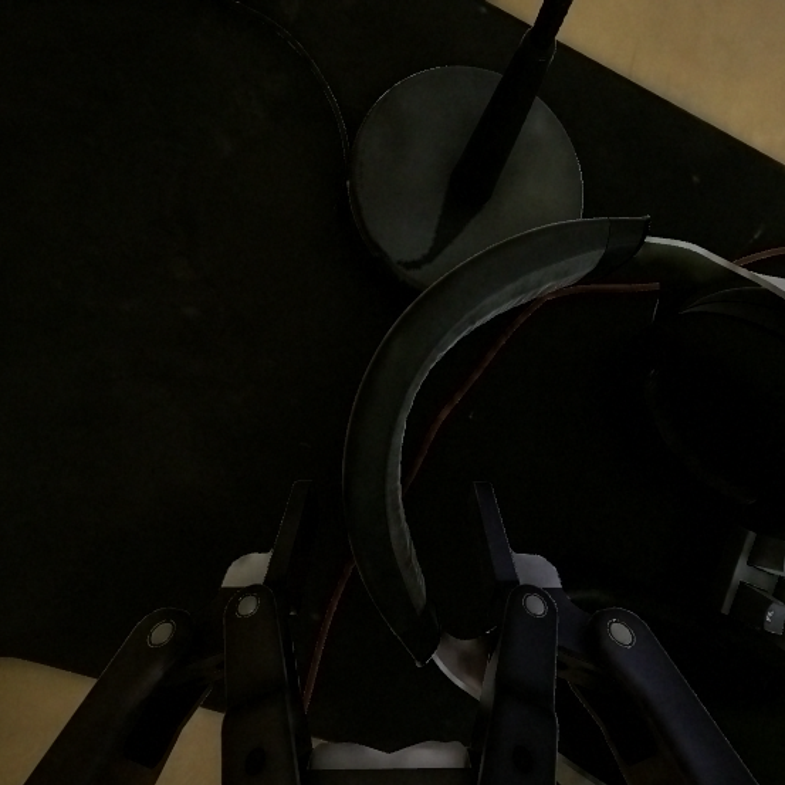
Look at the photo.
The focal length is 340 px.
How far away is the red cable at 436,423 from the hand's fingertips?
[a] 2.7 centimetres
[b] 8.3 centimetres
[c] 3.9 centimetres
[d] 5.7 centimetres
[d]
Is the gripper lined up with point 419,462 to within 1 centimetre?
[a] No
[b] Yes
[a]
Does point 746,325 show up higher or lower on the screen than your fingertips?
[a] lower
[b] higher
[b]
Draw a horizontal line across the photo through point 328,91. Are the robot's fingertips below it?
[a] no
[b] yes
[b]
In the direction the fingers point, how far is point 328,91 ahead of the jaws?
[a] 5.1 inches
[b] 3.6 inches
[a]
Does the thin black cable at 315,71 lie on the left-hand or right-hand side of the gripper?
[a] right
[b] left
[b]
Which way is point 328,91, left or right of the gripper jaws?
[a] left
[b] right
[a]
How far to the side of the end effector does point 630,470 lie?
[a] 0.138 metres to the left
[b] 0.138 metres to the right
[b]
